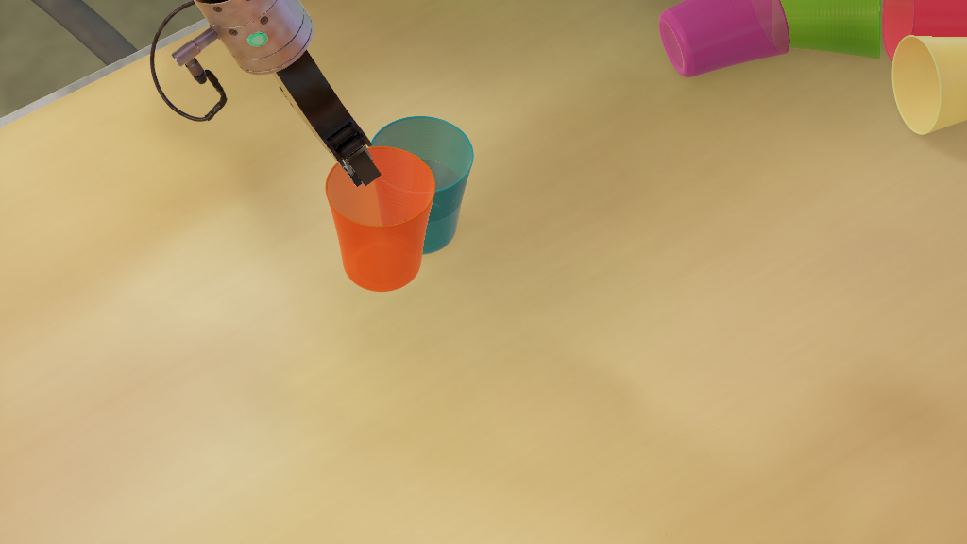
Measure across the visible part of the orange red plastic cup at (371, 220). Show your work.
Actual size ≈ 6.8 cm
Opposite edges: (336, 229), (431, 207)
Size in pixels = √((431 - 336)² + (229 - 207)²) = 98 px
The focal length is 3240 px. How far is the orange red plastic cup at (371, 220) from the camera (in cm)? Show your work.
Depth = focal length × actual size / size in pixels = 3240 × 6.8 / 98 = 224.8 cm
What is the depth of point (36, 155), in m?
2.382
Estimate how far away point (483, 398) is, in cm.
224.6
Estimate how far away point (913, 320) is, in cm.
230.4
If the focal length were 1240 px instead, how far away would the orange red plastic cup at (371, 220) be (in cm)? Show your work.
Depth = focal length × actual size / size in pixels = 1240 × 6.8 / 98 = 86.0 cm
